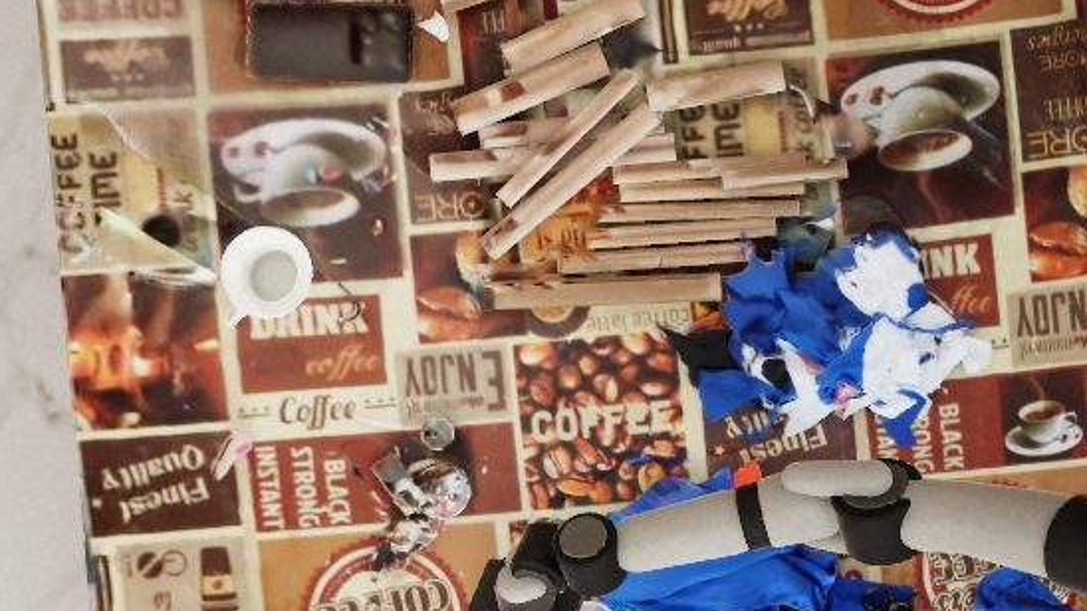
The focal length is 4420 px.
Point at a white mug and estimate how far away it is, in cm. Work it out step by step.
Position in the image: (268, 280)
Edge pixels: (263, 226), (268, 317)
Span in the image = sqrt((268 - 263)^2 + (317 - 226)^2) = 91 px
Physical span: about 9.1 cm
Distance = focal length * physical span / span in the image = 4420 * 9.1 / 91 = 442.0 cm
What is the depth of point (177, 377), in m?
4.538
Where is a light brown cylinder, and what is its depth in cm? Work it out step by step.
Position in the image: (582, 169)
Edge pixels: (486, 250), (654, 110)
Span in the image = sqrt((654 - 486)^2 + (250 - 110)^2) = 219 px
Physical span: about 22.4 cm
Distance = focal length * physical span / span in the image = 4420 * 22.4 / 219 = 452.1 cm
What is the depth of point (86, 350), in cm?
454.5
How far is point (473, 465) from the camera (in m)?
4.516
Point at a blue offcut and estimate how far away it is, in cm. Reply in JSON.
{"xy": [717, 385], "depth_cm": 450.0}
